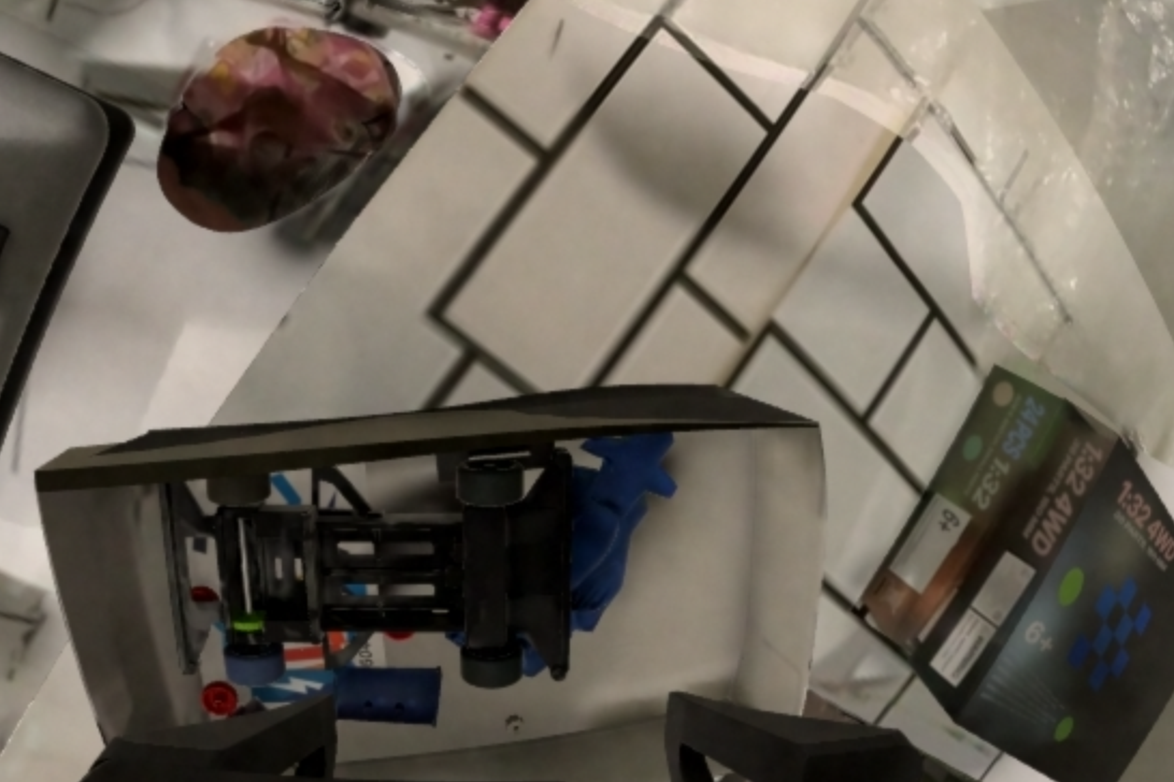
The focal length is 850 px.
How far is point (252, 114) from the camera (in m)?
0.82
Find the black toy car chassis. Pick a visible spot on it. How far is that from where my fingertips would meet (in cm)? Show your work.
Where the fingertips would meet: pixel (501, 721), depth ≈ 18.3 cm
Black toy car chassis: pixel (514, 553), depth ≈ 27.8 cm
Ahead = object depth - fingertip depth = 27.8 - 18.3 = 9.5 cm
Right of the fingertips ≈ 0.6 cm
Down from the fingertips ≈ -2.3 cm
Straight-line distance = sqrt(ahead^2 + right^2 + down^2) = sqrt(9.5^2 + 0.6^2 + (-2.3)^2) = 9.8 cm
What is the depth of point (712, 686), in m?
0.33
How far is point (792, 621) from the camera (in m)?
0.29
